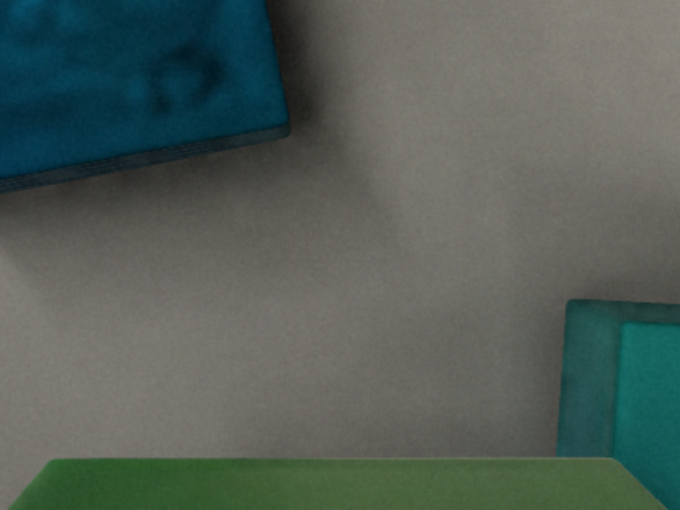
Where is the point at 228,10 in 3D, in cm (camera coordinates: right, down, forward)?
(-1.4, -3.1, 25.3)

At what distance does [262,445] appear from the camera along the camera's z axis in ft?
1.021

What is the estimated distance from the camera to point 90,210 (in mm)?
309

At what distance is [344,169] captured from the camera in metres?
0.310

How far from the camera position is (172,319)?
310 millimetres

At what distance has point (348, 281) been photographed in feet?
1.019

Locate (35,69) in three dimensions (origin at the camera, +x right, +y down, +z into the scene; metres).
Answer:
(-0.038, -0.023, 0.253)

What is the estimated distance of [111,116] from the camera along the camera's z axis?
0.254 metres

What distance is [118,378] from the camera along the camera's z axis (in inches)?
12.22

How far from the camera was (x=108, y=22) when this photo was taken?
253 mm

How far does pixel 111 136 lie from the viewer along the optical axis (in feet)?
0.832
